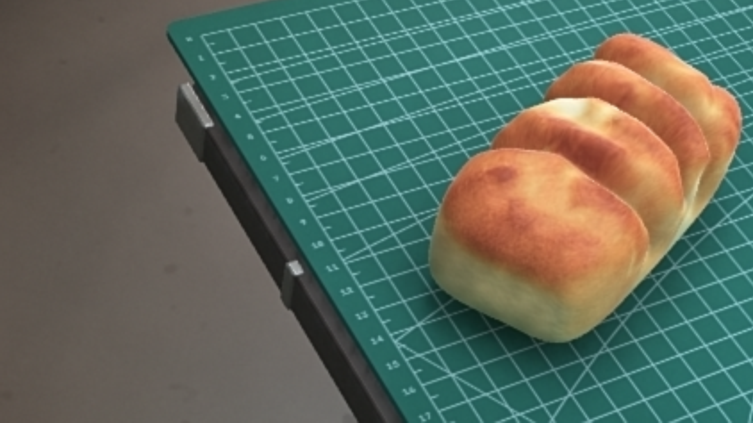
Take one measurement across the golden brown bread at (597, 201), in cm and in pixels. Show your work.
Physical size ~ 6.3 cm
Edges: (510, 121), (660, 259)
Size in pixels = sqrt((660 - 510)**2 + (259 - 121)**2) = 204 px
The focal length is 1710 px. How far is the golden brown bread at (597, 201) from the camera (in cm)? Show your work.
Distance = focal length * physical size / size in pixels = 1710 * 6.3 / 204 = 52.8 cm
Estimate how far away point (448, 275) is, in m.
0.506
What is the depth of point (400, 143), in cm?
56.7
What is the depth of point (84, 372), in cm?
142.0
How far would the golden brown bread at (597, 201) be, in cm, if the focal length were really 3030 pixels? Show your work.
Distance = focal length * physical size / size in pixels = 3030 * 6.3 / 204 = 93.6 cm
